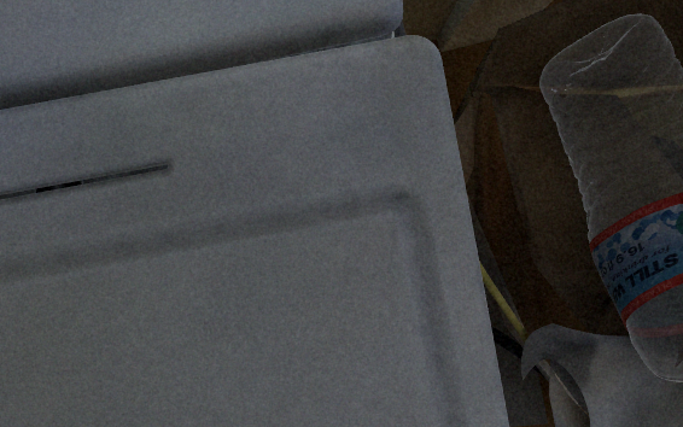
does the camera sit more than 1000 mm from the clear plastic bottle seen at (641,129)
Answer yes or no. no
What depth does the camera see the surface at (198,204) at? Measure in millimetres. about 458 mm
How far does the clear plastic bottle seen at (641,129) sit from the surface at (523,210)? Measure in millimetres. about 77 mm
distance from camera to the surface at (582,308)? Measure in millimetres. about 642 mm
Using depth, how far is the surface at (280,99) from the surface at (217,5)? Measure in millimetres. about 39 mm
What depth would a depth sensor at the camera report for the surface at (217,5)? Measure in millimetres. about 446 mm
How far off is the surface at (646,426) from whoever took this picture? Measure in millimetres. about 581 mm
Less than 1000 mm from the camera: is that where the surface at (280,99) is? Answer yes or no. yes
